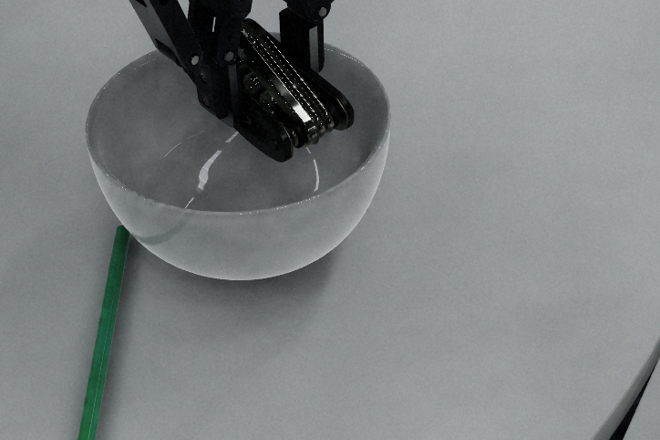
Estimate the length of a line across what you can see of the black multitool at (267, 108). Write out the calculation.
Real size ≈ 4.7 cm
Opposite edges: (243, 137), (305, 63)
Size in pixels = sqrt((305 - 243)^2 + (137 - 63)^2) = 97 px
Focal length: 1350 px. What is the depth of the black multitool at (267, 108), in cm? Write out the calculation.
Distance = focal length * real size / size in pixels = 1350 * 4.7 / 97 = 65.4 cm
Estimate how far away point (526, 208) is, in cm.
73.6
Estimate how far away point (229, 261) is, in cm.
64.3
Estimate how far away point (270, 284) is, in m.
0.698
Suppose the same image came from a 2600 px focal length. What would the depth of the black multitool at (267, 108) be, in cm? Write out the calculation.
Distance = focal length * real size / size in pixels = 2600 * 4.7 / 97 = 126.0 cm
